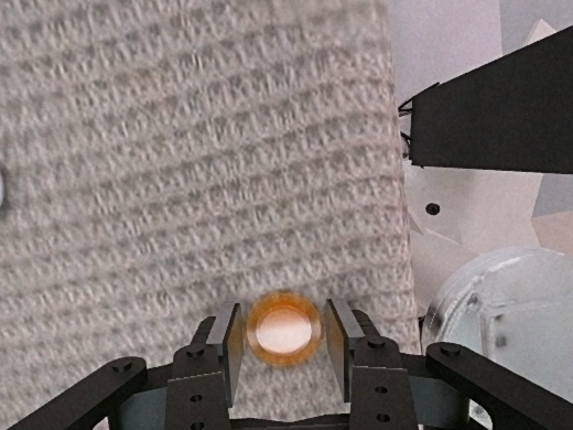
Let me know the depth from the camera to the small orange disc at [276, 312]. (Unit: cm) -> 14.9cm or so.
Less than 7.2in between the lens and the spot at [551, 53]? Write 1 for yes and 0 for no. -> 0
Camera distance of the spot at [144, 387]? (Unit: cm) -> Around 10.0cm.
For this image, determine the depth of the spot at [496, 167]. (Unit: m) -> I'd say 0.526m.
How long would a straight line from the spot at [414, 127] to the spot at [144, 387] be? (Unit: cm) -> Close to 82.2cm.
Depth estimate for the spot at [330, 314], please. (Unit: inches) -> It's about 5.6in away.
